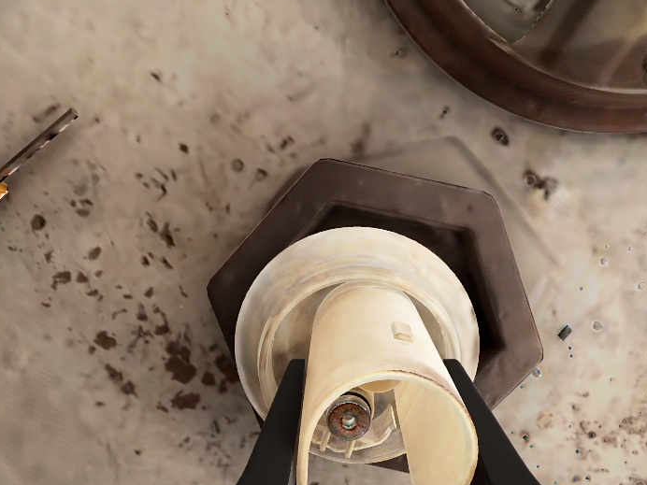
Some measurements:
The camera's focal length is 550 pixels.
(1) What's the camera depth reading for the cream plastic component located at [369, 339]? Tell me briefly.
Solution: I'd say 10.5 cm.
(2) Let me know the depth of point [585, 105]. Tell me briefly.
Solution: About 19.8 cm.
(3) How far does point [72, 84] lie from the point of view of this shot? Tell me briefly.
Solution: 20.9 cm or so.
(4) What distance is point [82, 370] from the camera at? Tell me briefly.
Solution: Looks like 23.0 cm.
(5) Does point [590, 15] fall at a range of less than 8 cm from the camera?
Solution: No
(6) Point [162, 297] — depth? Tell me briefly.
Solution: Approximately 22.4 cm.
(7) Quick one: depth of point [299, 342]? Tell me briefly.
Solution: It's about 15.5 cm away.
